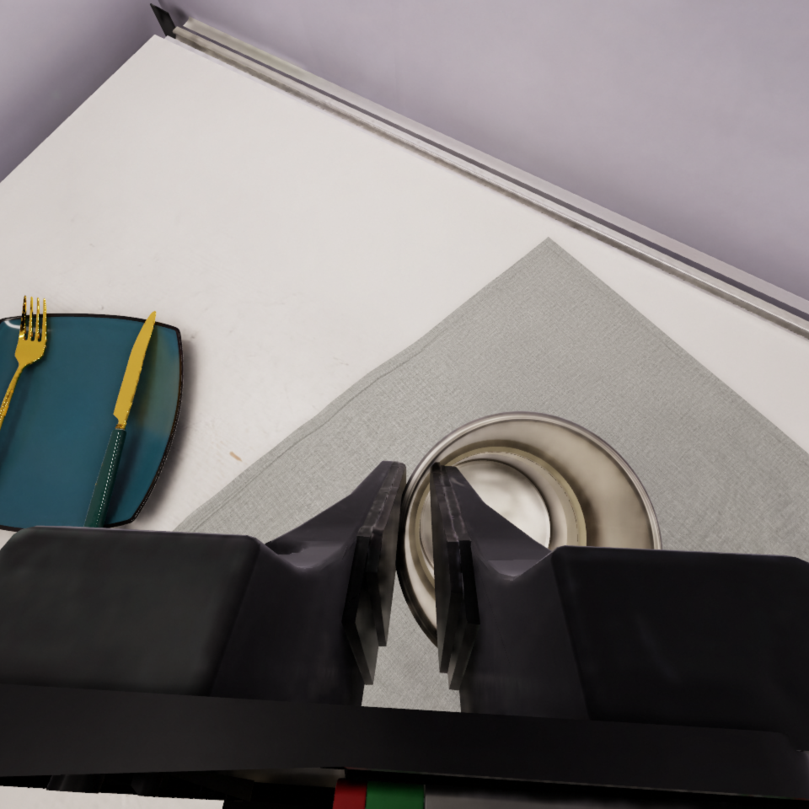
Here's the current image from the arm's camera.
The lateral correction needed for the gold fork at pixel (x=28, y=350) is to the left.
Measured left/right from the fingertips, the green-handled gold knife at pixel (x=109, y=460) sits 0.244 m left.
The fingertips would draw even with the green-handled gold knife after a forward move of 0.106 m.
Along the tool axis, the gold fork sits beyond the tool tip by 0.199 m.
